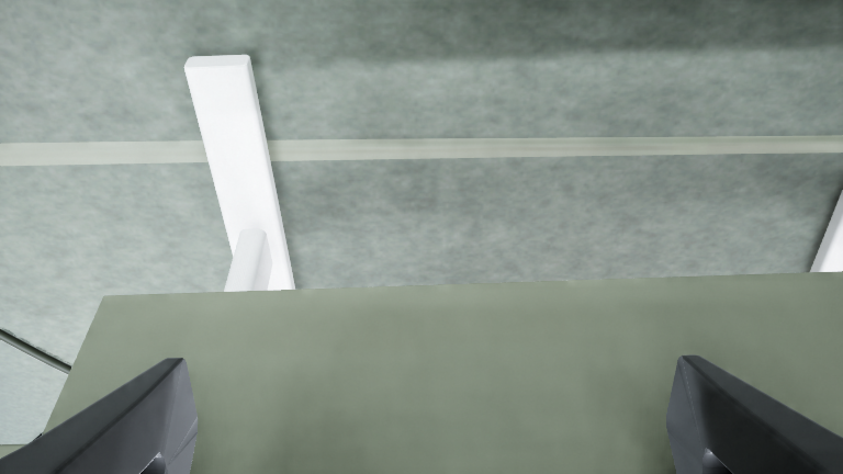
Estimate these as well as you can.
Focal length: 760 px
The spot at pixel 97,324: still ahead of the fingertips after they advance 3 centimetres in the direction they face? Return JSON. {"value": true}
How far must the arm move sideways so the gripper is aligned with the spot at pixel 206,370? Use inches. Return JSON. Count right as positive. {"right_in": -1.8}
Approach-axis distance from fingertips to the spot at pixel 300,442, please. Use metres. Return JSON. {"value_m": 0.016}
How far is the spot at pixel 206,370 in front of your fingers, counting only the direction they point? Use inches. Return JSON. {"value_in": 1.3}
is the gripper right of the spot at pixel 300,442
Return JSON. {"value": true}
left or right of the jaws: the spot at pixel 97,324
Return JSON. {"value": "left"}
